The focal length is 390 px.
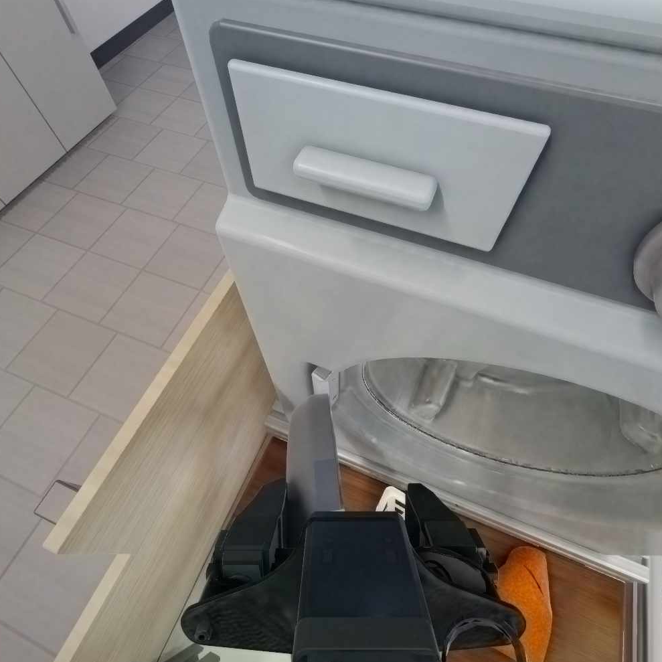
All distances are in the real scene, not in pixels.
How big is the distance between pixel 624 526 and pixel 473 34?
373 millimetres

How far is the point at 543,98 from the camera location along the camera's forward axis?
10.2 centimetres

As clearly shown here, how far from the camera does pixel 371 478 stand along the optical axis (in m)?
0.49

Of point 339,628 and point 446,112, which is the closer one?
point 339,628

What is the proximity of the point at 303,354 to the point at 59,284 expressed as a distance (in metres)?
1.89

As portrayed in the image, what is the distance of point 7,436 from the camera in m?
1.39

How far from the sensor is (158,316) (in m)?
1.63

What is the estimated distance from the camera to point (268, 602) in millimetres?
116

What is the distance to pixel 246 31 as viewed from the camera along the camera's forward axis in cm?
11.8

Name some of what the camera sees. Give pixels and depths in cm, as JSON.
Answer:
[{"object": "washing machine soap drawer", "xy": [456, 198], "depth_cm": 13.3}]

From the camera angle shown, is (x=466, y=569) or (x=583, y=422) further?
(x=583, y=422)

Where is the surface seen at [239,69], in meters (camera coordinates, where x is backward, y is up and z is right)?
(-0.124, 0.083, -0.029)

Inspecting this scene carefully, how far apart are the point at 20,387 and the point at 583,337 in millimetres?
1858

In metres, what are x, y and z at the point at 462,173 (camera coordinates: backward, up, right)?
(-0.124, 0.050, 0.042)

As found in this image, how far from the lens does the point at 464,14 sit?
0.10 meters

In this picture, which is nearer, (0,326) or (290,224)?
(290,224)

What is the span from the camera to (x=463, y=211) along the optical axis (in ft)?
0.45

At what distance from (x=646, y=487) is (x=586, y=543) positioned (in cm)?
14.2
